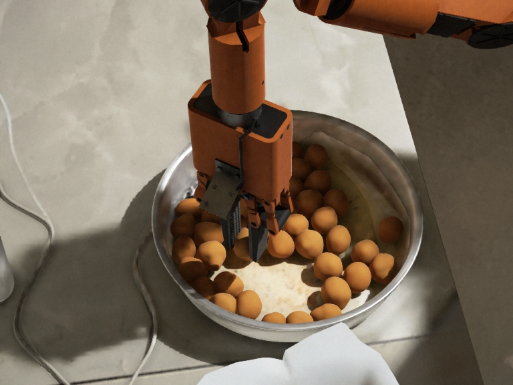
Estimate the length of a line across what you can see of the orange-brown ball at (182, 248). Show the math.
Actual size: about 2.5 cm
Edge pixels: (171, 253), (194, 243)
Size in the image = sqrt((194 - 171)^2 + (253 - 243)^2) = 25 px
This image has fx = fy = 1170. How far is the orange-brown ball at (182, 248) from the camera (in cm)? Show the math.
Depth = focal length * actual size / size in the image = 1170 * 2.5 / 25 = 117.0 cm
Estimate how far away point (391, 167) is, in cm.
121.4
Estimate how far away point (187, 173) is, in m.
1.232
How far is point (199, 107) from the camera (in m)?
0.970
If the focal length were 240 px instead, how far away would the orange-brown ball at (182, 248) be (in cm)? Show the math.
Depth = focal length * actual size / size in the image = 240 * 2.5 / 25 = 24.0 cm
